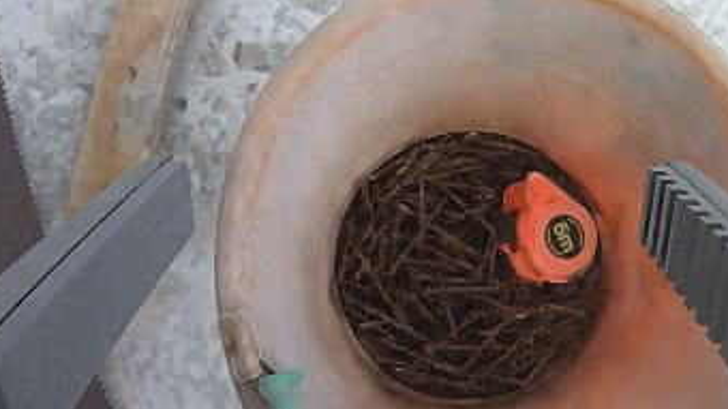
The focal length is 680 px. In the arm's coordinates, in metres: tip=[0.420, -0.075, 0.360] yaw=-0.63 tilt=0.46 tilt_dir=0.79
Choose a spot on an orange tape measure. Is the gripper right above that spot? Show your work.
Orange tape measure: at (540, 230)
Going straight down, the gripper lands at: (374, 252)
Offset right in the picture ≈ 0.103 m
Offset up in the picture ≈ 0.013 m
Picture right, in the arm's axes = (cos(yaw), sin(yaw)) = (cos(-0.63), sin(-0.63)) = (0.808, -0.589)
Picture up, in the arm's axes = (-sin(yaw), cos(yaw)) = (0.589, 0.808)
Move = offset right × picture right + offset up × picture up = 0.103 × (0.808, -0.589) + 0.013 × (0.589, 0.808) = (0.091, -0.050) m
New position = tip + move = (0.420, -0.075) + (0.091, -0.050) = (0.511, -0.125) m
Length of the move = √(0.091² + (-0.050)²) = 0.104 m
Lined up (within 0.02 m)? 0.104 ≥ 0.02, so no
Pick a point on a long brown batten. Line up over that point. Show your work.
Long brown batten: at (142, 103)
Going straight down, the gripper lands at: (374, 252)
Offset right in the picture ≈ -0.162 m
Offset up in the picture ≈ 0.097 m
Picture right, in the arm's axes = (cos(yaw), sin(yaw)) = (cos(-0.63), sin(-0.63)) = (0.808, -0.589)
Picture up, in the arm's axes = (-sin(yaw), cos(yaw)) = (0.589, 0.808)
Move = offset right × picture right + offset up × picture up = -0.162 × (0.808, -0.589) + 0.097 × (0.589, 0.808) = (-0.074, 0.174) m
New position = tip + move = (0.420, -0.075) + (-0.074, 0.174) = (0.346, 0.099) m
Length of the move = √((-0.074)² + 0.174²) = 0.189 m
Lined up already (within 0.02 m)? 0.189 ≥ 0.02, so no
